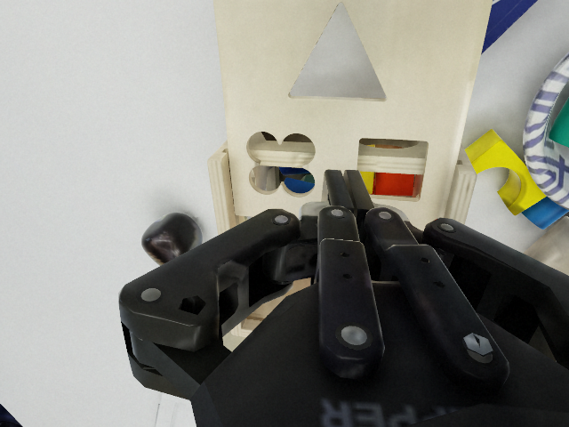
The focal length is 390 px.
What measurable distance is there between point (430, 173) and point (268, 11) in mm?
114

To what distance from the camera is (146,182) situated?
403 mm

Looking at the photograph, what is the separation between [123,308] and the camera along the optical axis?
0.277 feet

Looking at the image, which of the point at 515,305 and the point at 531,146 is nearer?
the point at 515,305

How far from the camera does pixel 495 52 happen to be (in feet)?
0.923

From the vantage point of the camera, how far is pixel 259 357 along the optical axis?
7.8 cm

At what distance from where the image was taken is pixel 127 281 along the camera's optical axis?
486 mm

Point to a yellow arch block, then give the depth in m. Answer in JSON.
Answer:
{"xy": [527, 193], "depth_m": 0.299}

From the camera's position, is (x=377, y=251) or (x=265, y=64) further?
(x=265, y=64)

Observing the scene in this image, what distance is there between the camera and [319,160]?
21.1 centimetres

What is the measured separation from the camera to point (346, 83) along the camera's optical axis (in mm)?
313

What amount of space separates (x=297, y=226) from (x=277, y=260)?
1.3 cm

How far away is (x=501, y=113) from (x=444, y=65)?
159mm

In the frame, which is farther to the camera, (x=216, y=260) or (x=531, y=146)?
(x=531, y=146)

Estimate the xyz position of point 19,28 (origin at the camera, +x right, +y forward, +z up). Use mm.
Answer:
(-238, 345, 166)

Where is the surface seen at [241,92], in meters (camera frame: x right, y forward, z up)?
(-0.022, 0.201, 0.063)

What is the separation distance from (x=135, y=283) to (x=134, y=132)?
1.054ft

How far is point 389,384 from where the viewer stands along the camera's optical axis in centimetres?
7.4
